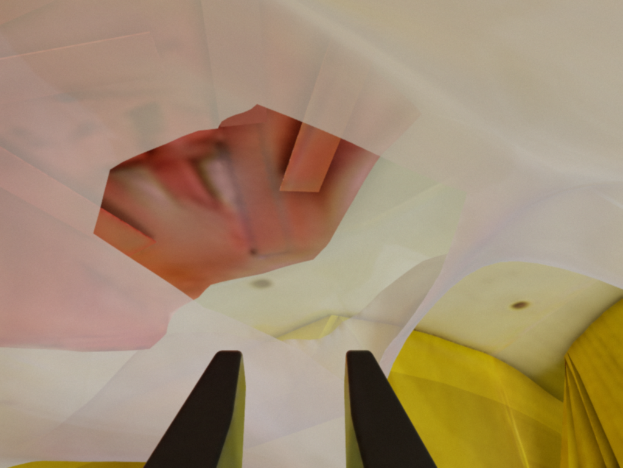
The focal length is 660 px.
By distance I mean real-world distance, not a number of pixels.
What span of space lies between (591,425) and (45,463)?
266 millimetres

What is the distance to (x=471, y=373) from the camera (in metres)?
0.275

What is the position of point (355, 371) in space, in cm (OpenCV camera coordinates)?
(0.7, 2.1, 10.2)

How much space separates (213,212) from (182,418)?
3.12 inches

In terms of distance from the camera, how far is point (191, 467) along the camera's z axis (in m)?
0.086

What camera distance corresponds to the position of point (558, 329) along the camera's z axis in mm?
273

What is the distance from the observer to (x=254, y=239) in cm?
17.6

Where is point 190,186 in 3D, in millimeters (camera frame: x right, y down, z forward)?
(-29, -11, 159)

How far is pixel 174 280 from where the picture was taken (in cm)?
18.6

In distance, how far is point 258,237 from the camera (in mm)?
175

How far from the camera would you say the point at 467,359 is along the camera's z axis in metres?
0.277

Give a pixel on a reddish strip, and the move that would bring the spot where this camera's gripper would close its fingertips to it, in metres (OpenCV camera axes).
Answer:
[314,161], offset (0.004, -0.039, 0.040)

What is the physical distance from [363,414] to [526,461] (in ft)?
0.744

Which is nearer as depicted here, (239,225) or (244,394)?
(244,394)

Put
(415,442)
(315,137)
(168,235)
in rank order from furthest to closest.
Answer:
(168,235) → (315,137) → (415,442)

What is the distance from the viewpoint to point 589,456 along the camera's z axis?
0.915ft

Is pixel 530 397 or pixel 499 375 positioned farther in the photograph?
pixel 530 397
